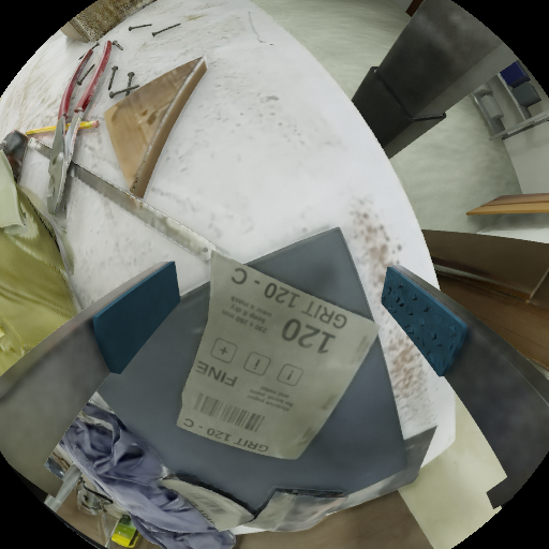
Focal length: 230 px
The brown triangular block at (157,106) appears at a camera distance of 12.1 cm.
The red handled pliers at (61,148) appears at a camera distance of 11.6 cm.
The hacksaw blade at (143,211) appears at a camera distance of 14.1 cm.
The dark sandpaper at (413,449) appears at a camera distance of 17.2 cm.
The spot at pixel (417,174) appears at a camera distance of 117.0 cm.
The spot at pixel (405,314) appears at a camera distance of 7.4 cm.
